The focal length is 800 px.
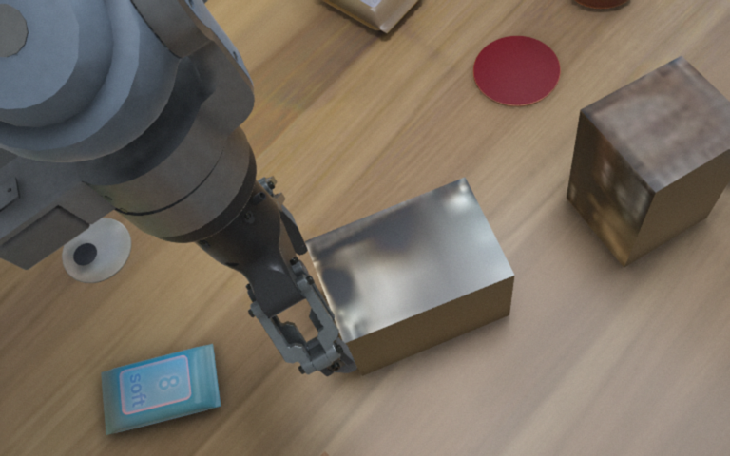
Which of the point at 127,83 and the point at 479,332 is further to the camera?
the point at 479,332

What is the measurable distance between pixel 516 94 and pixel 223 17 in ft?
1.109

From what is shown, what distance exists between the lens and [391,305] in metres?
0.624

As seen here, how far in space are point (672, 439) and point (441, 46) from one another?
0.444 meters

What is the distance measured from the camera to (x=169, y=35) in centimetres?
31.4

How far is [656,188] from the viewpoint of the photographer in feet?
1.921

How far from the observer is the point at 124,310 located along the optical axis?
29.63 inches

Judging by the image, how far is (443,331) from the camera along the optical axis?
675 mm

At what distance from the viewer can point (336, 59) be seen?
2.795 feet

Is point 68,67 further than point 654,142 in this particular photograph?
No

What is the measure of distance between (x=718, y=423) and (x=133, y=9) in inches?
22.08

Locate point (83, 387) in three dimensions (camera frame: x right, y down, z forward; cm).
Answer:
(-25.4, 14.4, 72.4)

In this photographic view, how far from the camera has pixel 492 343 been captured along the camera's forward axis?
698mm

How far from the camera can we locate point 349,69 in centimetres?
84.4

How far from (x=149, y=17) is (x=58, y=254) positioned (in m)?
0.539

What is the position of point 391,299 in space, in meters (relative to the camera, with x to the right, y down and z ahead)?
(0.020, 0.056, 0.626)

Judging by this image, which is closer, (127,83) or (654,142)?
(127,83)
